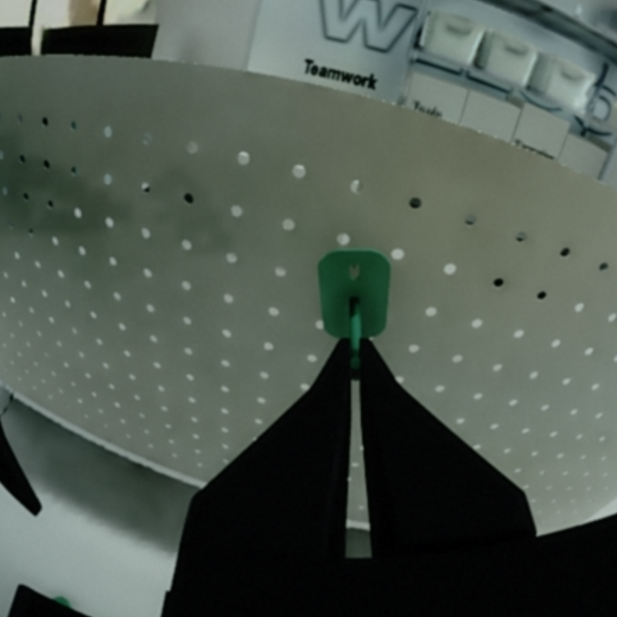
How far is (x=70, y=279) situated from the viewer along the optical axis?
8.95 inches

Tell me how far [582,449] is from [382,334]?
0.203 m

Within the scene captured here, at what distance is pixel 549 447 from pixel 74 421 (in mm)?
454

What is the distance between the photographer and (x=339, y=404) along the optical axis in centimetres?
7.5

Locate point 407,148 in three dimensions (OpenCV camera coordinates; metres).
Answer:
(0.039, -0.064, 0.140)

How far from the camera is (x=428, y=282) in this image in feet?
0.570

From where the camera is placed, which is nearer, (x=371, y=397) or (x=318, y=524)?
(x=318, y=524)

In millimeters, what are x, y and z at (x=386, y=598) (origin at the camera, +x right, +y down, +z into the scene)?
(8, 35, 36)

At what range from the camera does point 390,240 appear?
16.5cm

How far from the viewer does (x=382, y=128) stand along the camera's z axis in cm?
13.7

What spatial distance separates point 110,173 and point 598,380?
311mm

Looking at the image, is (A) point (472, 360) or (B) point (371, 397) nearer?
(B) point (371, 397)

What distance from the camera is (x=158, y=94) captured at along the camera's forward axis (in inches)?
5.73

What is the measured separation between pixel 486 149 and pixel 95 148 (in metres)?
0.190

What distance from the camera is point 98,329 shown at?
0.818 ft

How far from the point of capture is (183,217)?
0.181m

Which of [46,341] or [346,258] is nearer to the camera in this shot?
[346,258]
